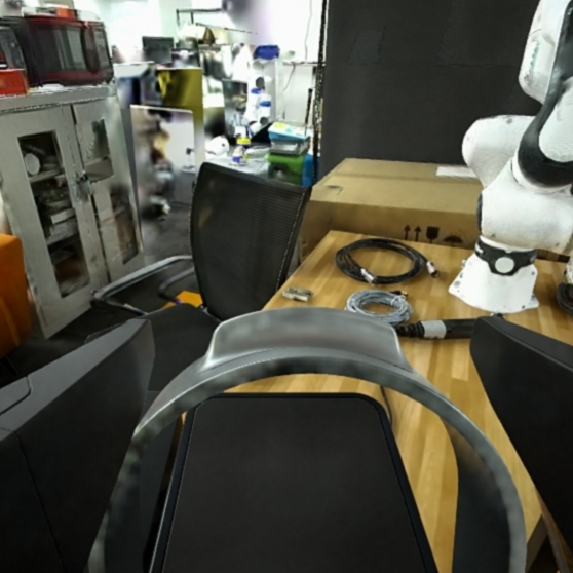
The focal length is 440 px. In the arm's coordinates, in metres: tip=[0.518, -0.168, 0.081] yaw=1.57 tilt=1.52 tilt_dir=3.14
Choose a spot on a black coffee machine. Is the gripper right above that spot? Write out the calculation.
Black coffee machine: at (357, 545)
Spot straight below the gripper: (311, 352)
Offset right in the image ~ 0.027 m
Offset up in the image ~ 0.021 m, after correcting for the viewing angle (in raw pixels, the point is below the landing spot)
Image right, in the arm's axes = (cos(yaw), sin(yaw)) = (cos(1.57), sin(1.57)) = (0.001, 1.000)
Image up, in the arm's axes = (-sin(yaw), cos(yaw)) = (-1.000, 0.001)
Move = offset right * image right + offset up * image up = 0.027 * (0.001, 1.000) + 0.021 * (-1.000, 0.001) = (-0.021, 0.027) m
Target = tip + move = (0.518, -0.168) + (-0.021, 0.027) = (0.497, -0.141) m
Length of the move = sqrt((-0.021)**2 + 0.027**2) = 0.034 m
Lined up (within 0.02 m)? 0.034 >= 0.02, so no
